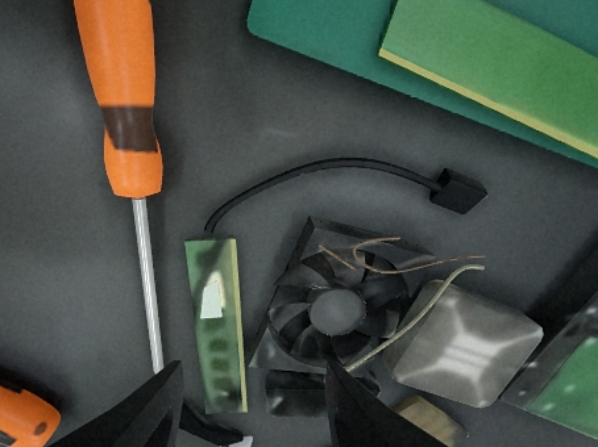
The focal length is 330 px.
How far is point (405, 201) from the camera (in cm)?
19.0
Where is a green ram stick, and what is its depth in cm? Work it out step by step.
Position in the image: (208, 291)
Edges: (195, 327), (242, 324)
Size in pixels = √((242 - 195)² + (327 - 324)²) = 47 px
Actual size ≈ 3.1 cm
Depth = focal length · actual size / size in pixels = 330 · 3.1 / 47 = 21.8 cm
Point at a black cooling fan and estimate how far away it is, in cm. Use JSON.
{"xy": [324, 295], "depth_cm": 18.9}
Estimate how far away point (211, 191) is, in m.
0.19
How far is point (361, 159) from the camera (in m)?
0.17
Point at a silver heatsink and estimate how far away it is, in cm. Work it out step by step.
Position in the image: (437, 355)
Edges: (426, 391), (496, 301)
Size in pixels = √((496 - 426)² + (391 - 301)²) = 114 px
Actual size ≈ 7.2 cm
Depth = focal length · actual size / size in pixels = 330 · 7.2 / 114 = 20.8 cm
